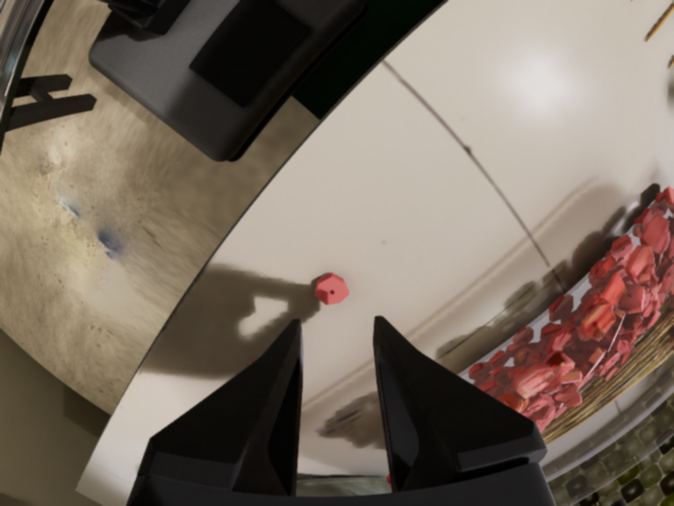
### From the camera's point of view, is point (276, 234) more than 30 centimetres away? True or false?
false

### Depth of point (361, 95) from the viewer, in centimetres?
The distance from the camera to point (361, 95) is 10.4 centimetres.

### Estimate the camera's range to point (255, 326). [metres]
From the lens, point (255, 326) is about 0.154 metres away.

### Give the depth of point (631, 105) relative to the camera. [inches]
The distance between the lens and point (631, 105) is 3.8 inches.

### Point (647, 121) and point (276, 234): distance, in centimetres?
Measured point to point, point (647, 121) and point (276, 234) are 20.9 centimetres apart.

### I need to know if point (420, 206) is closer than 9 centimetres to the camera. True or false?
false

